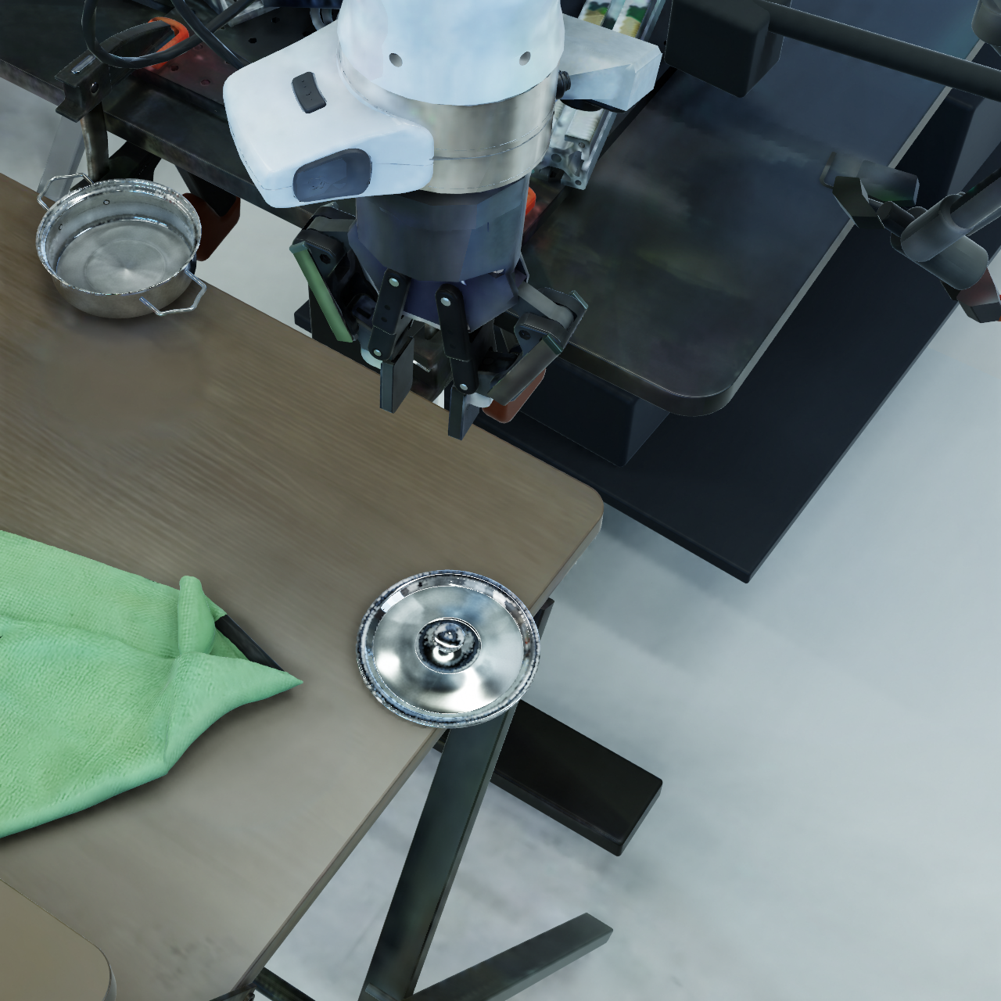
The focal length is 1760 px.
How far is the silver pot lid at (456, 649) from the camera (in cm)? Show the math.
Physical size ≈ 9.8 cm
Edges: (356, 649), (540, 649)
Apparent size = 540 - 356 = 184 px
Distance from the camera = focal length · physical size / apparent size = 1760 · 9.8 / 184 = 93.7 cm
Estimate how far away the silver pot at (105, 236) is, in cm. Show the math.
Physical size ≈ 9.8 cm
Edges: (35, 245), (198, 245)
Apparent size = 198 - 35 = 163 px
Distance from the camera = focal length · physical size / apparent size = 1760 · 9.8 / 163 = 105.8 cm
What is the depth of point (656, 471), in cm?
168.6
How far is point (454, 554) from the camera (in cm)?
97.8
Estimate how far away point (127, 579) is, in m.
0.957
